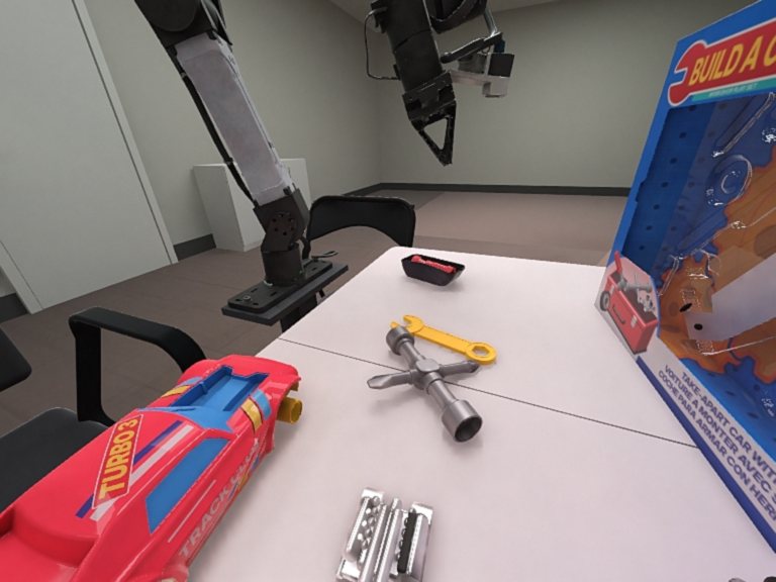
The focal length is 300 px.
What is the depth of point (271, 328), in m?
1.764
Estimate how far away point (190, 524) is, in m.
0.165
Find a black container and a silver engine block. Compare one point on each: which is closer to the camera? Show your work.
Black container: at (433, 277), depth ≈ 50.4 cm
Silver engine block: at (378, 543), depth ≈ 16.8 cm
Comparison: 16.8 < 50.4
Closer: silver engine block
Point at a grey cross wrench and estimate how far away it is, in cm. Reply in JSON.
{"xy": [425, 369], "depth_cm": 28.6}
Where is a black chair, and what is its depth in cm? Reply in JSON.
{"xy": [365, 212], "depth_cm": 110.7}
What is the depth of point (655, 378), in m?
0.291
